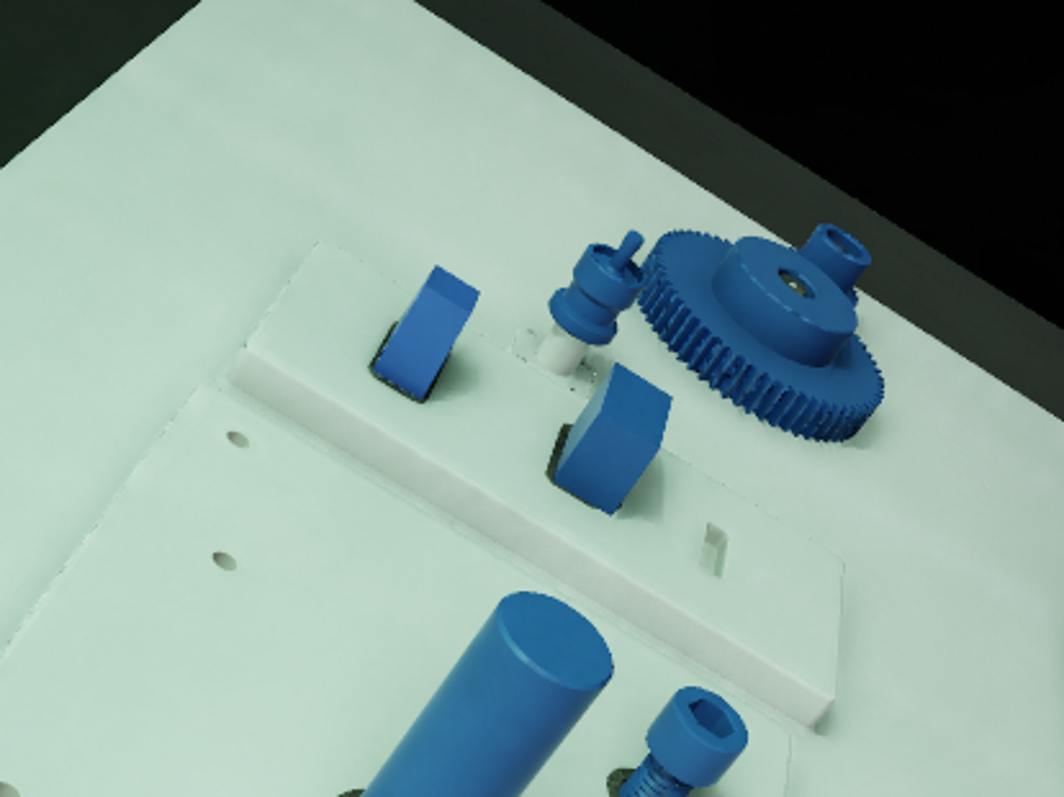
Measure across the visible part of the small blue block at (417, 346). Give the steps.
Physical span ~ 2.2 cm
Edges: (395, 385), (457, 278)
Span in pixels = sqrt((457 - 395)**2 + (385 - 278)**2) = 124 px
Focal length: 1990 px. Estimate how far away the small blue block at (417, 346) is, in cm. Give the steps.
Depth = focal length * physical span / span in pixels = 1990 * 2.2 / 124 = 35.3 cm
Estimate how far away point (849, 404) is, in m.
0.439
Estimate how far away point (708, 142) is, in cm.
56.9
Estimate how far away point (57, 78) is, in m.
0.387
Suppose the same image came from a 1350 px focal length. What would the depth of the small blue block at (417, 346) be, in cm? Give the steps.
Depth = focal length * physical span / span in pixels = 1350 * 2.2 / 124 = 24.0 cm
